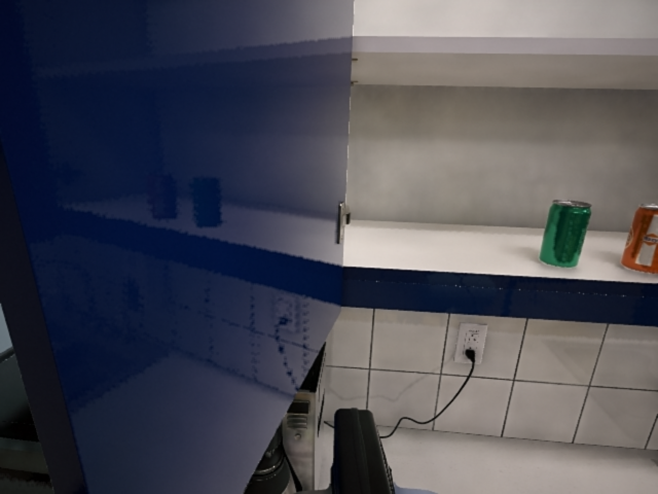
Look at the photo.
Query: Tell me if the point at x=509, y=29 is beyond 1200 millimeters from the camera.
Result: no
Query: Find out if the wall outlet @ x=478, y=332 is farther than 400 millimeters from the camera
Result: yes
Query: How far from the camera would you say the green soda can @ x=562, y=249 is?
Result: 564 millimeters
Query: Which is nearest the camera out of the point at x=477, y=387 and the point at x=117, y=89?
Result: the point at x=117, y=89
